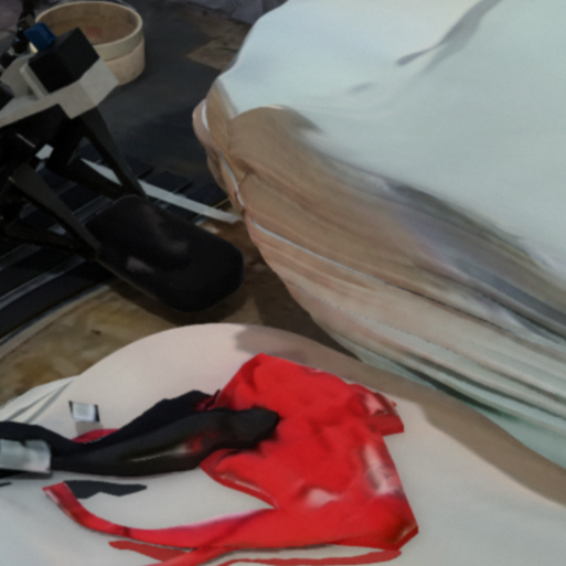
What's the camera-distance offset of the beige tape roll at 82,6 beyond point 373,10? Roughly is fine. Don't use digits.
Answer: thirty centimetres
Can you tell how far the black case at 192,271 is from the camera? Roughly is fine. Don't use digits.
Answer: one hundred thirty-one centimetres
what is distance of point 4,274 to the camera
Roughly is fine. Don't use digits.
Answer: one hundred thirty-nine centimetres
What depth would a depth sensor at the camera report for point 109,33? Roughly is fine. Don't use digits.
Answer: one hundred sixty-nine centimetres
is point 67,187 closer than 200 centimetres to the camera
Answer: yes
Depth to point 35,134, please. Roughly is fine. Don't use digits.
Answer: one hundred thirty-four centimetres
Guess how far point 295,418 is from the lens. Roughly is fine. Don't use digits.
Answer: one hundred thirteen centimetres
